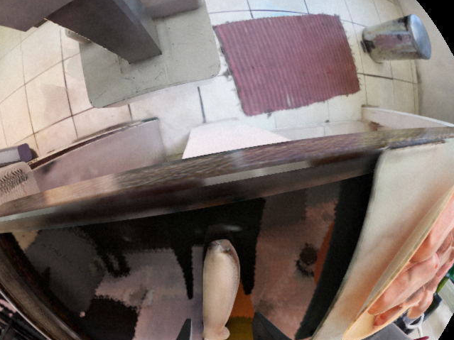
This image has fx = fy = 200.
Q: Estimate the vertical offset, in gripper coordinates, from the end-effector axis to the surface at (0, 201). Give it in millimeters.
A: 65 mm up
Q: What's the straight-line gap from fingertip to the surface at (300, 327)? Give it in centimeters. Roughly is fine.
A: 10 cm
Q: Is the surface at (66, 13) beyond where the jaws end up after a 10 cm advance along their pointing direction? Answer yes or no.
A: yes
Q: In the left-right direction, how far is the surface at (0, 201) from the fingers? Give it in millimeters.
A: 197 mm to the left
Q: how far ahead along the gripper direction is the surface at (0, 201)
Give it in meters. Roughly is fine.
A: 0.03 m
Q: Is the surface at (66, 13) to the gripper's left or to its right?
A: left
